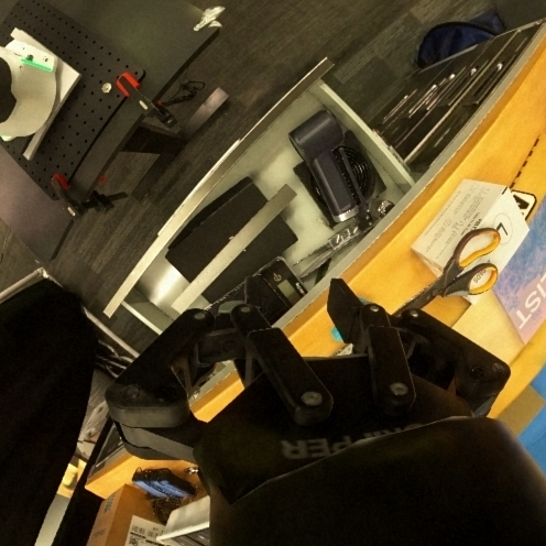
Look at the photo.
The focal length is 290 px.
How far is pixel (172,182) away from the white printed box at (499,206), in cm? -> 124.4
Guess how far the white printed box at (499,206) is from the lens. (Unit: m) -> 0.272
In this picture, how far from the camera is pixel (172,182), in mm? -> 1229
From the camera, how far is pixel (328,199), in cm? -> 45.9
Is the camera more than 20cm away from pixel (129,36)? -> yep
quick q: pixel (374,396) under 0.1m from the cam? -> yep
